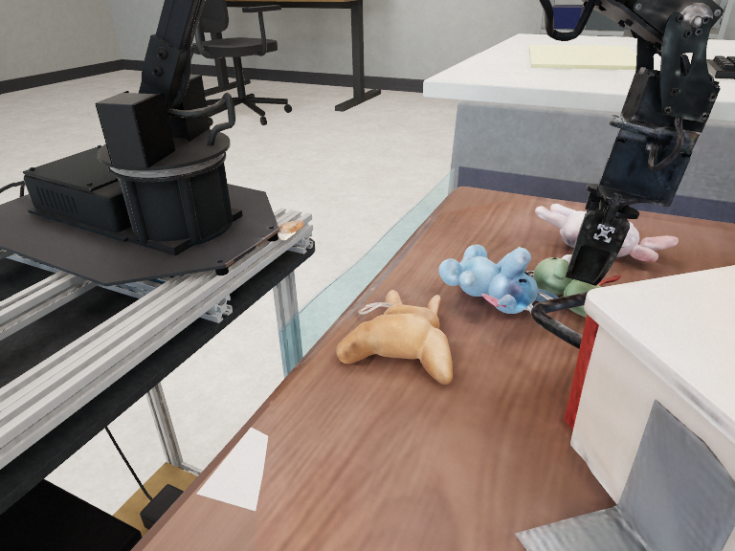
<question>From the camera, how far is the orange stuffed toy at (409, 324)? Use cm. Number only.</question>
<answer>34.6</answer>
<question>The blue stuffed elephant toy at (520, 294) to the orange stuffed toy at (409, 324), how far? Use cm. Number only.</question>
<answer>9.5</answer>
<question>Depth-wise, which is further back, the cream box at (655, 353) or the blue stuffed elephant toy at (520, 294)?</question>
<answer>blue stuffed elephant toy</answer>
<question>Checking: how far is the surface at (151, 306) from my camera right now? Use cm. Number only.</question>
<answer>39.0</answer>
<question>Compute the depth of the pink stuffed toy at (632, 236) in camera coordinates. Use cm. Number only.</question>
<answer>46.4</answer>
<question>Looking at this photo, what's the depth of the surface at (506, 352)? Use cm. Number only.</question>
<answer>36.5</answer>
